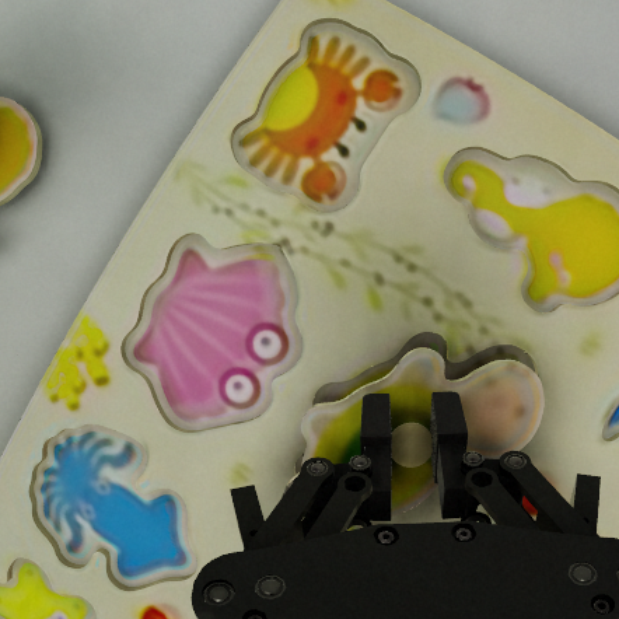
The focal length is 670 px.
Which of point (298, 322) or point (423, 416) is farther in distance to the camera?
point (298, 322)

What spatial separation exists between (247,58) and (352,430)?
12.1cm

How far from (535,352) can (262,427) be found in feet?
0.290

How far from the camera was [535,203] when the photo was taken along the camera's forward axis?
201mm

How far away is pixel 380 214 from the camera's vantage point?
0.202 metres

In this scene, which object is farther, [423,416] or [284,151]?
[284,151]

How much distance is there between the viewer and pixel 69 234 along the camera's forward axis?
8.62 inches

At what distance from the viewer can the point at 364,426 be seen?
6.49 inches

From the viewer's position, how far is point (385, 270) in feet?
0.664

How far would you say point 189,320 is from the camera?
0.213 m

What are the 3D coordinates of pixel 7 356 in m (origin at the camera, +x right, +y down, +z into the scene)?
(-0.108, 0.019, 0.222)

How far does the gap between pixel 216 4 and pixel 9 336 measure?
0.138 meters

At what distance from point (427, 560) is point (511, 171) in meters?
0.128

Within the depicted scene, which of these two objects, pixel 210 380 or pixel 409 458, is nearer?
pixel 409 458

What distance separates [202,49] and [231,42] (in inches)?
0.41

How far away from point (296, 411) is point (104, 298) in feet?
0.235

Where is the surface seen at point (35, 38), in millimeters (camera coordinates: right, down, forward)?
(-103, -98, 218)

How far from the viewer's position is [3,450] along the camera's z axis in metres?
0.224

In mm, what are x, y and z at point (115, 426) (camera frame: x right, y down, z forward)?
(-64, 39, 211)

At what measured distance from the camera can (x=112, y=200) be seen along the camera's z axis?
217 millimetres

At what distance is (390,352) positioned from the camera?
20.3cm
